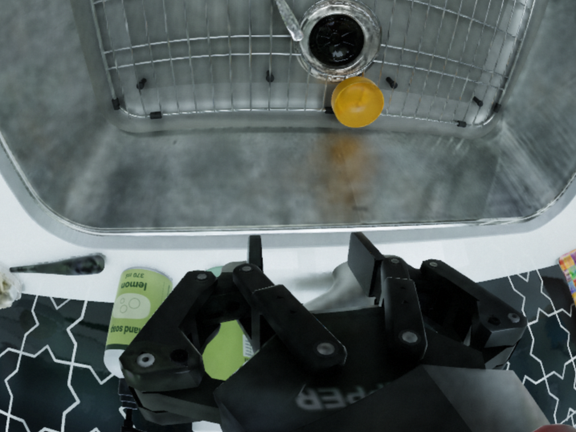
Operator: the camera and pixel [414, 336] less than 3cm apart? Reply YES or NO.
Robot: NO
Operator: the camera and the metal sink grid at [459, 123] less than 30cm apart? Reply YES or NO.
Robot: NO
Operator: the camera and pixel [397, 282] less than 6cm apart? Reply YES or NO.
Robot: NO
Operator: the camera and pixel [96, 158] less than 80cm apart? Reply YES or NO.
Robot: YES
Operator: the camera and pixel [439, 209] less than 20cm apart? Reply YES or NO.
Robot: NO
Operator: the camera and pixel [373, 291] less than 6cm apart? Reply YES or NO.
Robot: NO
